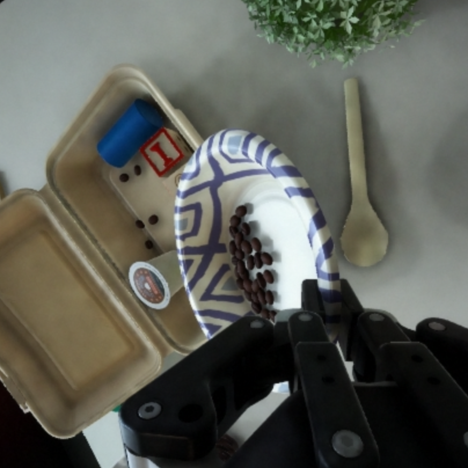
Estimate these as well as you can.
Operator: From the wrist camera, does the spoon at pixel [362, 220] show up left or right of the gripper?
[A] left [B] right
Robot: B
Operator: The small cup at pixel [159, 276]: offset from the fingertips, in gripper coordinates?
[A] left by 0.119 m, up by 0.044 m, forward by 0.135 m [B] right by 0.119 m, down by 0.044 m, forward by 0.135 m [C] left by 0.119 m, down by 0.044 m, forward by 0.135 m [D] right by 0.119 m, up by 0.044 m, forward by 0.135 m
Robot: C
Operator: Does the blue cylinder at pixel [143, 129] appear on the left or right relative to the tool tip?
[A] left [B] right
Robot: A
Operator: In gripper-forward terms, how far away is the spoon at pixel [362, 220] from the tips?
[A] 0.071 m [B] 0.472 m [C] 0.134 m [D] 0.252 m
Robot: C
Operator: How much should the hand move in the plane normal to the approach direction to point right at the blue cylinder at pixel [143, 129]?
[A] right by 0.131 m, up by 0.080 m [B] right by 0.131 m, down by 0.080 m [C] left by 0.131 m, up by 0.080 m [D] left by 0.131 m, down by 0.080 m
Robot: C
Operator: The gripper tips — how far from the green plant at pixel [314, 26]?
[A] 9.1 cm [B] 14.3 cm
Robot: B
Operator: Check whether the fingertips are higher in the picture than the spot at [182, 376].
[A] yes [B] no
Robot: A
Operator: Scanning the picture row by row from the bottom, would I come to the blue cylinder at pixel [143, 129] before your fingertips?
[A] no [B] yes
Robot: A
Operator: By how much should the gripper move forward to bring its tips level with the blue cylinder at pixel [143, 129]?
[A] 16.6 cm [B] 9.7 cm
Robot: A
